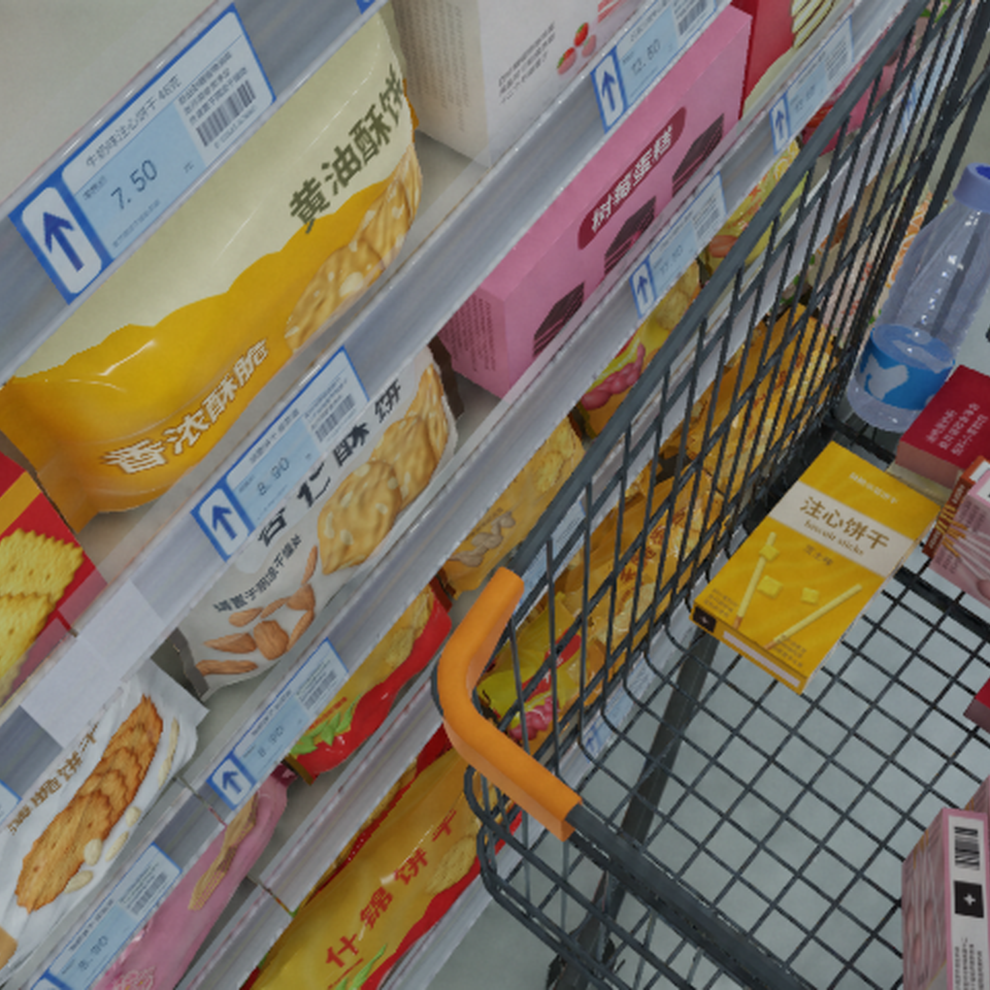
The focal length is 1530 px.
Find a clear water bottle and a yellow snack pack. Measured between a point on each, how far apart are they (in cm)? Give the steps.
Clear water bottle: pixel (935, 293), depth ≈ 93.2 cm
Yellow snack pack: pixel (764, 619), depth ≈ 90.6 cm
Difference in the image plane ≈ 22.5 cm
Depth difference = 93.2 − 90.6 = 2.6 cm
Total distance = √(difference in the image plane² + depth difference²) = √(22.5² + 2.6²) = 22.6 cm
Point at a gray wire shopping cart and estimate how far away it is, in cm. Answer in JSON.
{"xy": [522, 782], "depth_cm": 58.5}
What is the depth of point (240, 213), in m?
0.554
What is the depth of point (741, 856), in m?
1.304
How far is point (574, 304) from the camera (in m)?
0.845
